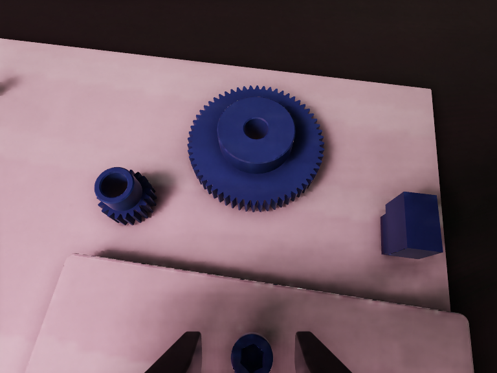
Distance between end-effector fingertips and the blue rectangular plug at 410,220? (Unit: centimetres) Around 7.1 centimetres to the blue rectangular plug at 410,220.
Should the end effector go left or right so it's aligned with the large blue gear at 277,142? Going by the photo, right.
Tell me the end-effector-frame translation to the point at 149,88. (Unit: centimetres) The fingertips will meet the point at 149,88 after a gripper-frame move of 5.3 centimetres to the left, 8.0 centimetres up and 9.5 centimetres forward.
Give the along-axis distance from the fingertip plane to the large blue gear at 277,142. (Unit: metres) Approx. 0.053 metres.
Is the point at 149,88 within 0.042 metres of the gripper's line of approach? No
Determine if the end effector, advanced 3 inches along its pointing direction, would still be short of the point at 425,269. No
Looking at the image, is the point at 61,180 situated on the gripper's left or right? Should be left.
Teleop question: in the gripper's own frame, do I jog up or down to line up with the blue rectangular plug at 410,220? To aim directly at the blue rectangular plug at 410,220, the end effector must shift, in its own frame, up.
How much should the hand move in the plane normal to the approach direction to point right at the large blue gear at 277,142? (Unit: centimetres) To center the large blue gear at 277,142 on the tool axis, the gripper moves 1.2 centimetres to the right and 5.4 centimetres up.
